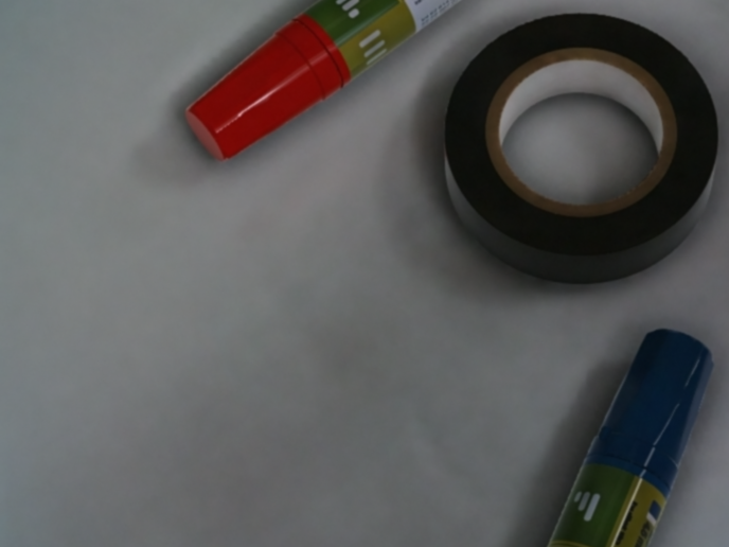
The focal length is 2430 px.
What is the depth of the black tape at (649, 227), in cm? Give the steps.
Real size ≈ 6.1 cm
Edges: (444, 148), (718, 148)
Size in pixels = 718 - 444 = 274 px
Distance = focal length × real size / size in pixels = 2430 × 6.1 / 274 = 54.1 cm
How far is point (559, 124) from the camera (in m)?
0.57
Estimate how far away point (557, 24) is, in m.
0.56
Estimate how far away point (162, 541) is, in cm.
52.8
